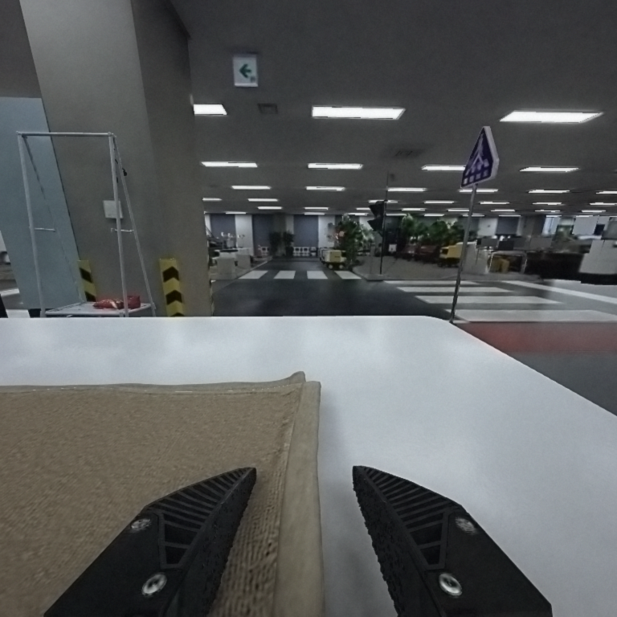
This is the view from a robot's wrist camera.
How much more must the gripper move forward for its fingers to be level with pixel (x=600, y=426)?
[A] 1 inch
[B] 2 inches
Answer:
B
which way to nudge the arm for pixel (x=2, y=464), left or right
[A] left
[B] right
Answer:
A
Is it a move to the right to line the TCP up with pixel (x=600, y=426)?
[A] Yes
[B] No
Answer:
A
The gripper tips — how far from pixel (x=202, y=453)?
[A] 1 inch
[B] 3 inches
Answer:
B
